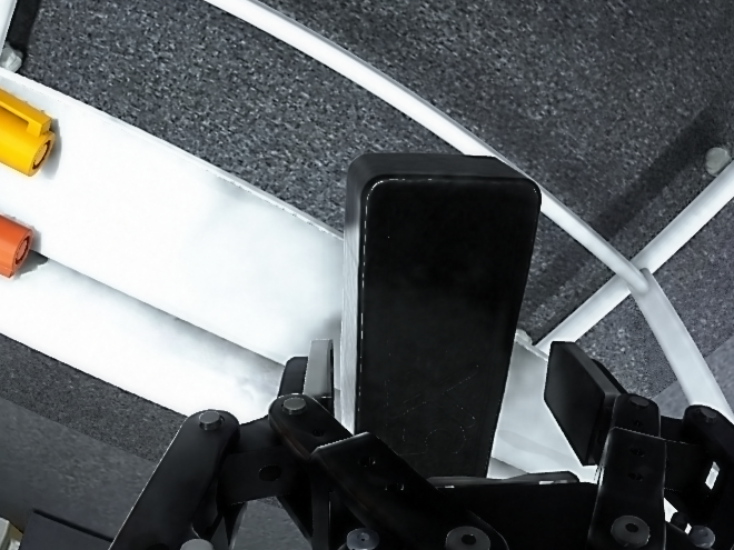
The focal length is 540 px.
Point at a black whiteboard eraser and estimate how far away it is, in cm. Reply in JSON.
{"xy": [475, 248], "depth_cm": 13.8}
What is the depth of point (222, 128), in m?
0.91
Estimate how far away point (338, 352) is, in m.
0.21
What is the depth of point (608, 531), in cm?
6.9
